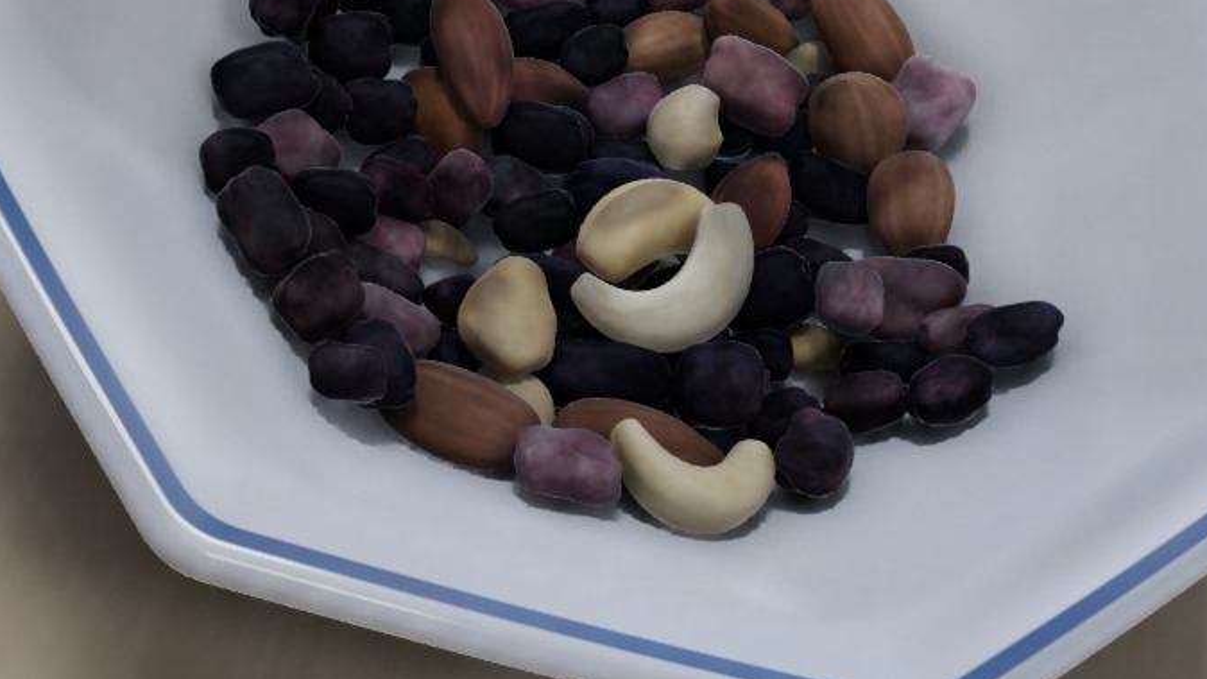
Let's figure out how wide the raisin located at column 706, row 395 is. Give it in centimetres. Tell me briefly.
Something like 1.1cm.
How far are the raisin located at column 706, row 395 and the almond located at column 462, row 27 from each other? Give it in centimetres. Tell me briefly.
About 5.9cm apart.
